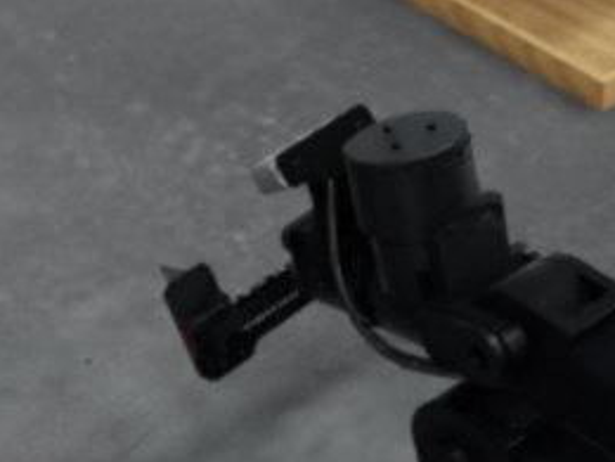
Query: How far is the spot at <100, 50> from where the picture was taken?
Result: roughly 1.55 metres
Query: hey which is further back, the spot at <74, 264> or the spot at <22, 41>
Result: the spot at <22, 41>
Query: If I'm looking through this camera, how far away is the spot at <552, 143>?
Result: roughly 1.43 metres
Query: How far does the camera sit from the spot at <121, 370>?
Result: roughly 1.25 metres
Query: So how far away from us is the spot at <370, 313> in this picture?
Result: roughly 1.03 metres
Query: Depth to the spot at <426, 276>, please.
Result: roughly 0.97 metres
